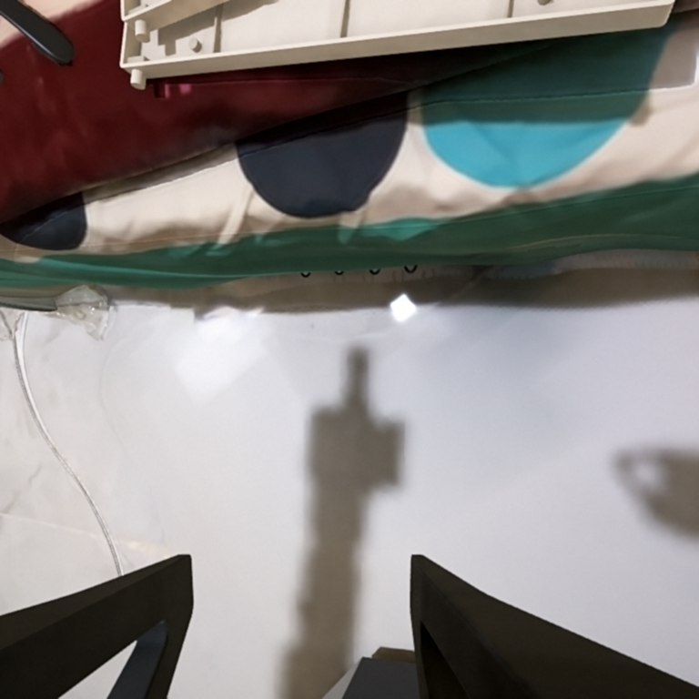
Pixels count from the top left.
- need to line up on the black curved handle, how much each way
Use a full sentence.
- To point right at the black curved handle, I need to shift 6.2 in left and 8.0 in up.
- Tell me the horizontal and vertical moves to align the end effector with pixel (173, 67). Use a full sentence.
- Getting the TCP in line with pixel (173, 67) takes 3.0 in left and 7.0 in up.
- Alignment to pixel (327, 2), two components please: lateral and vertical. Use a full sentence.
- The sideways and vertical offset from the gripper's axis to pixel (327, 2) is 0.0 in right and 7.6 in up.
- Find the gripper displacement, left-right and up-down in the camera view, that aligns it with pixel (77, 30). Use a full sentence.
- Aiming the tool tip at pixel (77, 30) without moving forward requires 5.6 in left and 8.3 in up.
- Forward gap along the approach axis between gripper tips and the black curved handle? Use a full sentence.
- Along the tool axis, the black curved handle sits beyond the tool tip by 6.9 in.
- Determine the axial distance between the fingertips and pixel (173, 67). Use a full sentence.
- Only counting the approach direction, pixel (173, 67) is forward of the fingertip plane by 5.8 in.
- How far does the arm still need to advance before the fingertips are even with pixel (327, 2)? Use a full sentence.
- Along where the gripper points, the separation between its tips and pixel (327, 2) is 4.8 in.
